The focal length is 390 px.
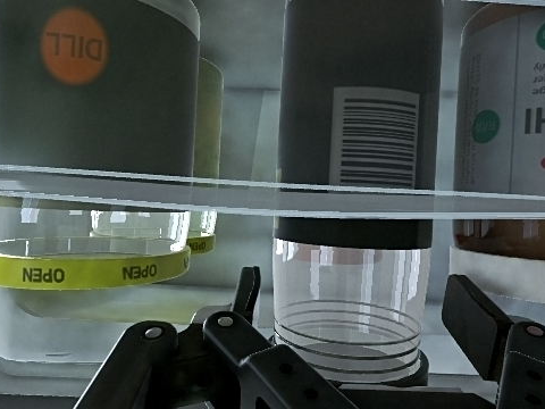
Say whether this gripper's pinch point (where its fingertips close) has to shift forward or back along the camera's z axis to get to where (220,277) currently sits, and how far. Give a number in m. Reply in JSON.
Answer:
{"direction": "forward", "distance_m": 0.170}

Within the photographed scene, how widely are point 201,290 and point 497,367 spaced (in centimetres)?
25.0

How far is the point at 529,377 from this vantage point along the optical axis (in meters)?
0.084

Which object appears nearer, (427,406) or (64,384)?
(427,406)

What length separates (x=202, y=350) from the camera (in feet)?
0.352

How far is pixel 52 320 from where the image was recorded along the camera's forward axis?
222mm

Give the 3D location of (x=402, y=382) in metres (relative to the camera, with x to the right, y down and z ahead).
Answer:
(0.046, 0.063, 0.136)

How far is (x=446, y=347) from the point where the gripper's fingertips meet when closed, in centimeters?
12.2

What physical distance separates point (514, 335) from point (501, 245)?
5.2 centimetres

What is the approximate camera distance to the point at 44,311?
233 millimetres

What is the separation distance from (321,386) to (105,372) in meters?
0.048

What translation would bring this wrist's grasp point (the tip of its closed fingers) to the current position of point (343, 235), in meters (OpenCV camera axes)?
(-0.008, -0.023, -0.032)

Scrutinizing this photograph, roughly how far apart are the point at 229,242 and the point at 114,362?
242 mm

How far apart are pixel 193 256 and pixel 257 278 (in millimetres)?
206

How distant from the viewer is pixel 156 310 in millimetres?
269

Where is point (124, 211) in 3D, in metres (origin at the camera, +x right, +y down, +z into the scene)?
(-0.056, 0.003, 0.151)

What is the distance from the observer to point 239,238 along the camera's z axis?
33.5cm

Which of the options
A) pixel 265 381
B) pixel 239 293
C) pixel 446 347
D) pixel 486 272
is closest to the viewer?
pixel 265 381

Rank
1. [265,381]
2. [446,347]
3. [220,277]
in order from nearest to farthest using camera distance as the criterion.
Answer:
[265,381], [446,347], [220,277]

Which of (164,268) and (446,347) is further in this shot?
(446,347)

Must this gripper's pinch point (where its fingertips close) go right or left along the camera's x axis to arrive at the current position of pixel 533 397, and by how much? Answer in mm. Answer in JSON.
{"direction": "right", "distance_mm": 22}

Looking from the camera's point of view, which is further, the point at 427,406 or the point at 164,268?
the point at 164,268

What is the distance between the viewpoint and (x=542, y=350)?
0.101 meters

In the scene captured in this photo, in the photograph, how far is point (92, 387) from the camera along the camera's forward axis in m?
0.085

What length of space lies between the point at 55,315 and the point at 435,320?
0.243m

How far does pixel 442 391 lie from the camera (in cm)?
9.1

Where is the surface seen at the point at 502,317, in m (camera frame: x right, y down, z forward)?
(0.073, 0.036, 0.120)
